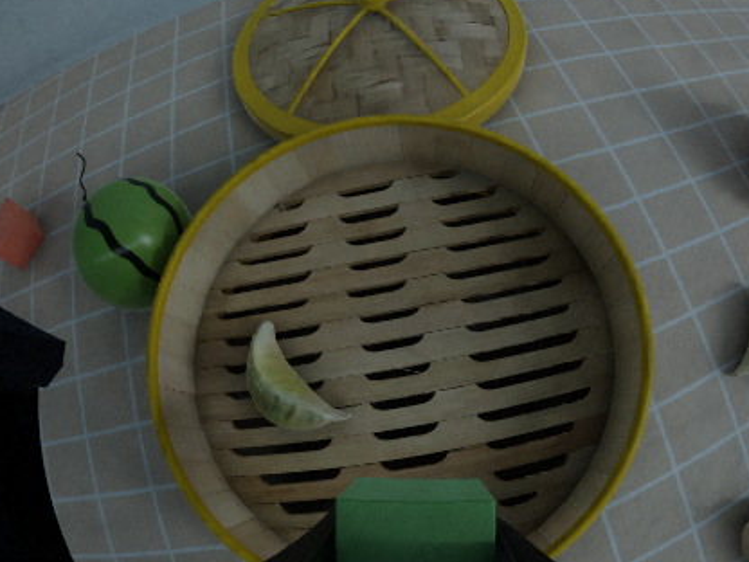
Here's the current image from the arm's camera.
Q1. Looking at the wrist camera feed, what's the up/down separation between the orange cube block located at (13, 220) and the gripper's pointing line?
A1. Up by 99 mm

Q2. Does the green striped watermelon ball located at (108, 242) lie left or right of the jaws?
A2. Left

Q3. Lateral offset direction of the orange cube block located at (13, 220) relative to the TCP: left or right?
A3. Left

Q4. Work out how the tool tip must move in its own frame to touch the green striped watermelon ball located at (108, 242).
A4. Left by 152 mm; up by 82 mm; forward by 72 mm

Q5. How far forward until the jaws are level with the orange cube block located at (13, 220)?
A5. 121 mm

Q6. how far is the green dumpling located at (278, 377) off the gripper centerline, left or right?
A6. Left by 62 mm

